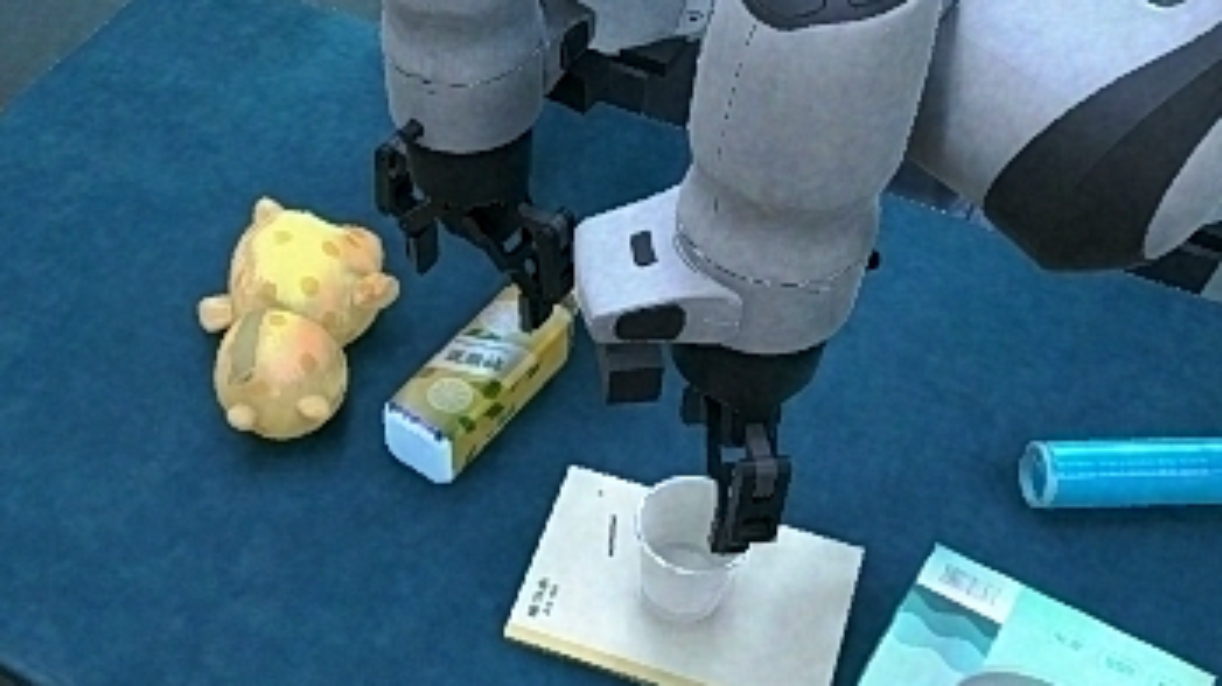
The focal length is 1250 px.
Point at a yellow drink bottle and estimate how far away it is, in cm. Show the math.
Location: (428, 404)
Edges: (451, 343), (518, 409)
Apparent span = sqrt((518 - 451)**2 + (409 - 343)**2) = 94 px
Real span ~ 6.8 cm
Depth = focal length * real span / apparent span = 1250 * 6.8 / 94 = 90.4 cm
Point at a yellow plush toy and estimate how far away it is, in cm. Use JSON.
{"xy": [292, 309], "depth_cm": 90.8}
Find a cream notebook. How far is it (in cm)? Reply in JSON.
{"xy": [747, 656], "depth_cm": 80.4}
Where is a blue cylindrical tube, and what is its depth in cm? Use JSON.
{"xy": [1066, 477], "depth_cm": 83.3}
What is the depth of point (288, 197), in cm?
108.2
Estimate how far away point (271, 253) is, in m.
0.912
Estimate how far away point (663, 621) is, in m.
0.822
